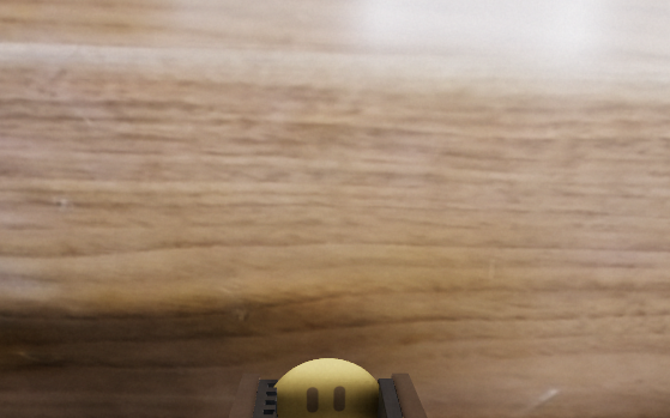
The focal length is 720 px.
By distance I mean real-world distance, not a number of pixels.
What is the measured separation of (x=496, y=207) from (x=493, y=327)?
0.038 m

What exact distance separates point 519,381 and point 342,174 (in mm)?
87

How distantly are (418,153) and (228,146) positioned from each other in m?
0.056

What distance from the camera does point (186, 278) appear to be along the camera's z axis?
0.709 ft

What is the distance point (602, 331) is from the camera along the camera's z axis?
0.224 meters

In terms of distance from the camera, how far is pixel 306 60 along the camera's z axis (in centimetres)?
20.5

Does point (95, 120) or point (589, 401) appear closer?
point (95, 120)

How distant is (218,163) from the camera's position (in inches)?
8.27

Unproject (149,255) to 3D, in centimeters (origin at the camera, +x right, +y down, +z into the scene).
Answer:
(-5.6, 1.4, 21.4)

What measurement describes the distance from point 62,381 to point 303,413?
0.358 ft

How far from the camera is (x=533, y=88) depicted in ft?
0.686

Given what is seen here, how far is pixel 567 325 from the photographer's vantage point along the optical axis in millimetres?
223

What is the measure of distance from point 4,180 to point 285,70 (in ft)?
0.292

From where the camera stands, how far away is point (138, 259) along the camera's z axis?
21.5 cm

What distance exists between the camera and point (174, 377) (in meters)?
0.222

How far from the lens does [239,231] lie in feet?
0.702

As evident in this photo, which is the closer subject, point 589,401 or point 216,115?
point 216,115

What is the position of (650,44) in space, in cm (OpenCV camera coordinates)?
(8.9, -4.6, 20.8)

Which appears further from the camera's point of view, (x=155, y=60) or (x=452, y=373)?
(x=452, y=373)

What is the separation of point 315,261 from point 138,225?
0.178 ft

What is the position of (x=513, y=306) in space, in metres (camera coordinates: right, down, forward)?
(0.055, 0.030, 0.221)
